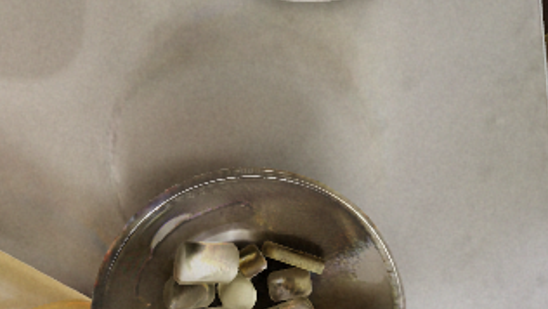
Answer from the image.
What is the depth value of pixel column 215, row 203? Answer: Maybe 0.200 meters.
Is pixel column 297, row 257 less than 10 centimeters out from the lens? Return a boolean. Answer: false
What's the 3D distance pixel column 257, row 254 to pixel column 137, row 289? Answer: I get 0.067 meters.
